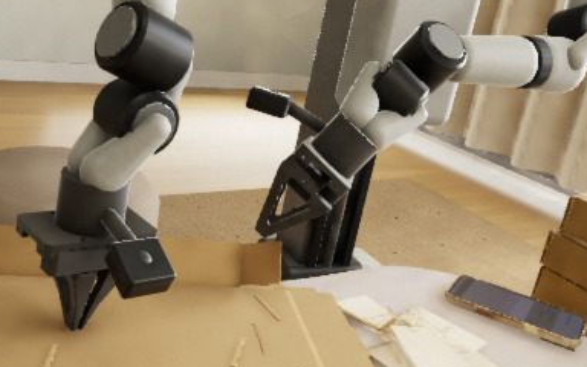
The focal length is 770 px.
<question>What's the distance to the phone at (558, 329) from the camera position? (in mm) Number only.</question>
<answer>885</answer>
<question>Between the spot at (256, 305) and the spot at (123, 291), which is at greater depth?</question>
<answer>spot at (256, 305)</answer>
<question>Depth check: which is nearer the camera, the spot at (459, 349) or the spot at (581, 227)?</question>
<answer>spot at (459, 349)</answer>
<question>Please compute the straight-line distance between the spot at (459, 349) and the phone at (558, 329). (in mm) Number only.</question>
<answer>153</answer>
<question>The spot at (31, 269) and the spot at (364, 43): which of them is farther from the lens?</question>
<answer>spot at (364, 43)</answer>
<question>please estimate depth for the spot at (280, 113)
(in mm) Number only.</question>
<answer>781</answer>
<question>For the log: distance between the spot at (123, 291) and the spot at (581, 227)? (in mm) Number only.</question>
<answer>659</answer>
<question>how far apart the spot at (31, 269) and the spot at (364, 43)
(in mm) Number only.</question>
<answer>535</answer>
